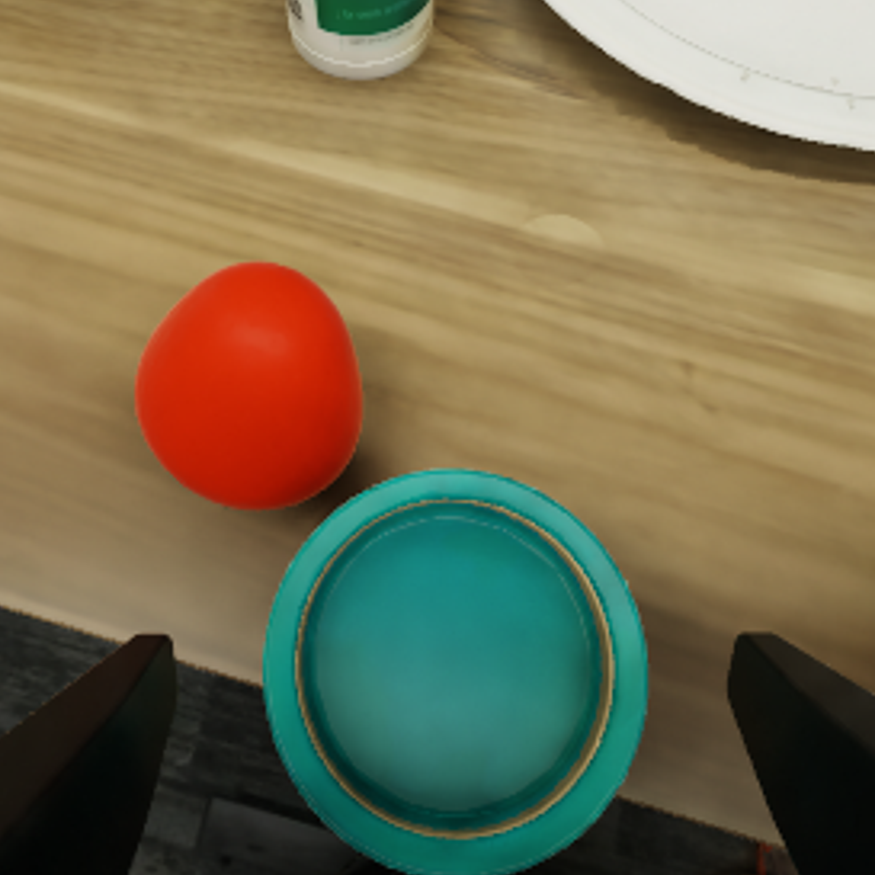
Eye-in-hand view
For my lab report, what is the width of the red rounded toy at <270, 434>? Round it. 4 cm.
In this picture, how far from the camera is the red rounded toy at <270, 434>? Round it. 12 cm.
